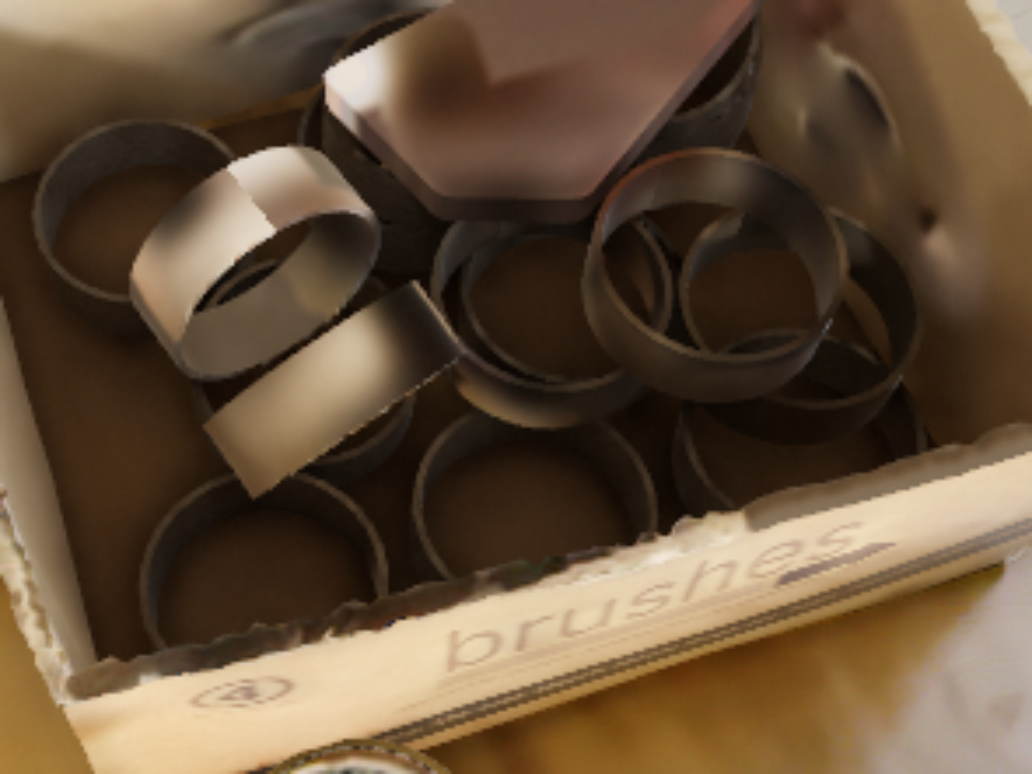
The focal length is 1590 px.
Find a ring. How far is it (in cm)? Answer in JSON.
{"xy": [414, 341], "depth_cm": 47.8}
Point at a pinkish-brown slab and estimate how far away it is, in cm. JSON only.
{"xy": [606, 57], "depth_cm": 55.6}
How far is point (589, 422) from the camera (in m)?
0.550
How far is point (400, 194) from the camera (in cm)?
57.3
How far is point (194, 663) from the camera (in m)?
0.387
